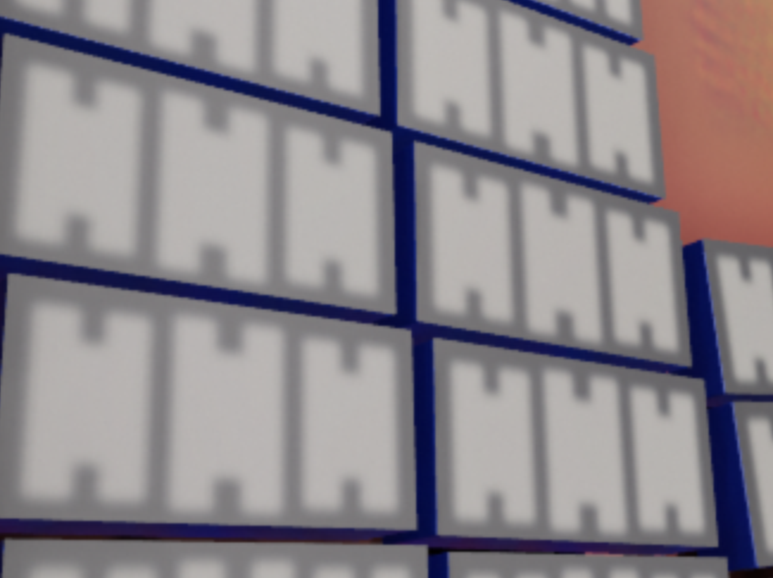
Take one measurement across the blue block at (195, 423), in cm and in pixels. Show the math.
True size ≈ 2.1 cm
Edge pixels: (193, 537), (198, 300)
Size in pixels = √((198 - 193)² + (537 - 300)²) = 237 px
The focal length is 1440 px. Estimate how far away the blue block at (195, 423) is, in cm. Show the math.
Depth = focal length · true size / size in pixels = 1440 · 2.1 / 237 = 12.8 cm
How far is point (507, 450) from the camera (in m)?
0.153
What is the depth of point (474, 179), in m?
0.162
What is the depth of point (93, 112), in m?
0.131
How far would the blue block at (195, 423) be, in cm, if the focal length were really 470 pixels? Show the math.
Depth = focal length · true size / size in pixels = 470 · 2.1 / 237 = 4.2 cm
